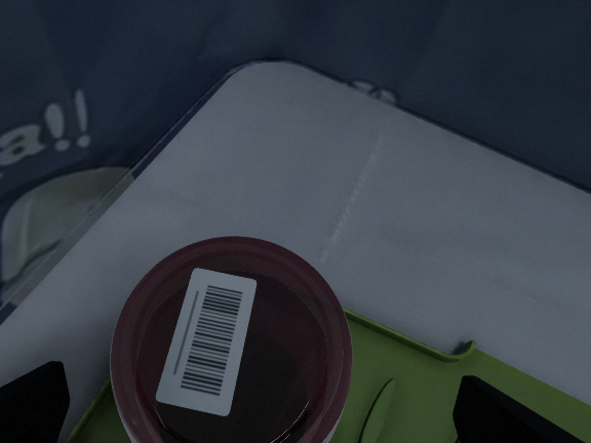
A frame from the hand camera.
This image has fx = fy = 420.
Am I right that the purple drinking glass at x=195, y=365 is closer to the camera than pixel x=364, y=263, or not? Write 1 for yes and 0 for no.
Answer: 1
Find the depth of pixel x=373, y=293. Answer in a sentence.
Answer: It's 241 mm away.
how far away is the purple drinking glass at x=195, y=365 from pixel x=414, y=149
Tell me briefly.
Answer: Somewhere around 246 mm.
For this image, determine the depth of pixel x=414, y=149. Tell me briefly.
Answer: About 297 mm from the camera.
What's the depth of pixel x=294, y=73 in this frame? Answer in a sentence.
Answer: It's roughly 320 mm from the lens.
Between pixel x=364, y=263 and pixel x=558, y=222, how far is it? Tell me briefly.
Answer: Best guess: 132 mm.
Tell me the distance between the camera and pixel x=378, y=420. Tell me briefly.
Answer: 205 mm from the camera.
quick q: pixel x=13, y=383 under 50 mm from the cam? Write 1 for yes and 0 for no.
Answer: 0
